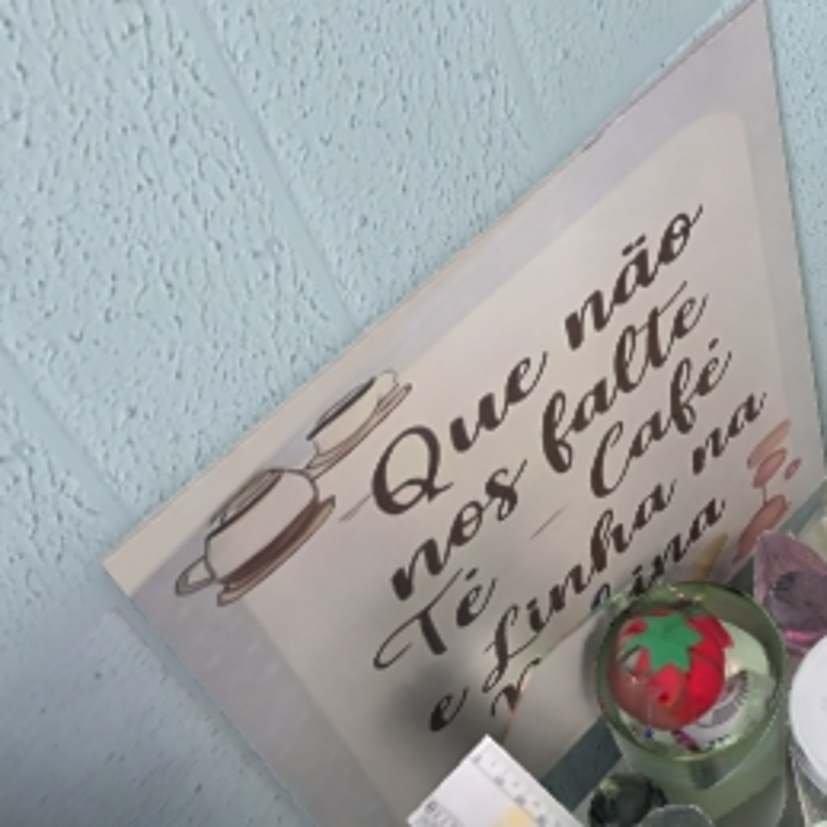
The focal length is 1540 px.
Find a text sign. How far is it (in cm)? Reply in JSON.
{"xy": [384, 614], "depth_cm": 56.4}
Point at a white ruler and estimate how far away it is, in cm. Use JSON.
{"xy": [477, 803], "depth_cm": 46.7}
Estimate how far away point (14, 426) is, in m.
0.411
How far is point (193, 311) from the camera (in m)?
0.437
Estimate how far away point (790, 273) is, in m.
0.663
